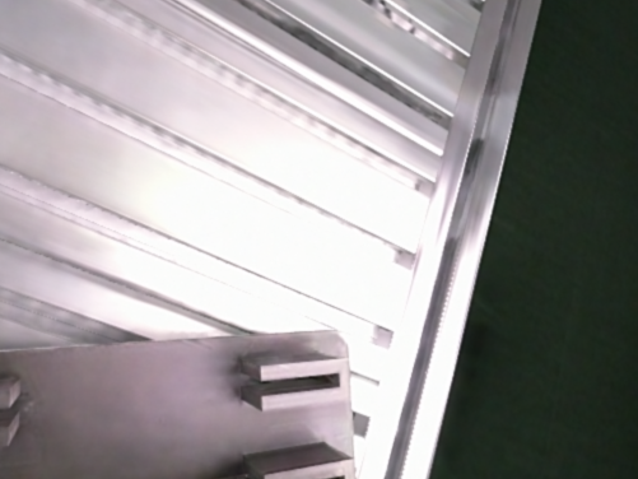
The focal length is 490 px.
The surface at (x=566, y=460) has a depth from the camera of 140.3 cm.
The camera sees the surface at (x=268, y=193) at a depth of 22.5 cm.
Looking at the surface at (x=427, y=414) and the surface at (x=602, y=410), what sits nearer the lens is the surface at (x=427, y=414).
